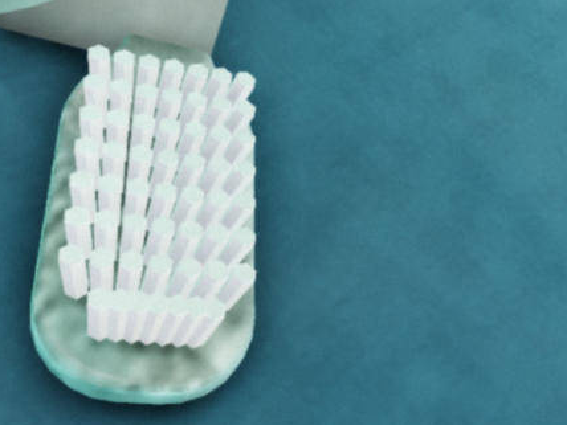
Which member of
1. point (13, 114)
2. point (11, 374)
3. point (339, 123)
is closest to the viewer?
point (11, 374)

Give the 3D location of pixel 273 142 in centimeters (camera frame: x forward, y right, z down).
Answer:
(16.4, -0.2, -1.4)

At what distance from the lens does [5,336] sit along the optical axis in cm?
12.9

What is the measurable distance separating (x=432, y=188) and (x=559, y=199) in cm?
3.2

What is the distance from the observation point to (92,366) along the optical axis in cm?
12.1

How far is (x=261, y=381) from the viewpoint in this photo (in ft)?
0.448

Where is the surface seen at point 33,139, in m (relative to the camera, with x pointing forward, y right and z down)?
(0.149, -0.044, -0.013)

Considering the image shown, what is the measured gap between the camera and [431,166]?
17.3 centimetres

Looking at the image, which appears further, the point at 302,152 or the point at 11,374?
the point at 302,152

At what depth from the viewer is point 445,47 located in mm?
194

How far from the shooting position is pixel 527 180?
179mm

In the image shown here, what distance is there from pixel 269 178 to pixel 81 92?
0.125 feet

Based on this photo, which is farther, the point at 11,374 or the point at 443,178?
the point at 443,178

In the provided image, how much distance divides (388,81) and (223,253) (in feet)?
0.235

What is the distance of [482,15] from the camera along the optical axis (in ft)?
0.672

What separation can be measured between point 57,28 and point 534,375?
11.2 centimetres

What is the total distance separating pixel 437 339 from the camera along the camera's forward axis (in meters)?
0.150
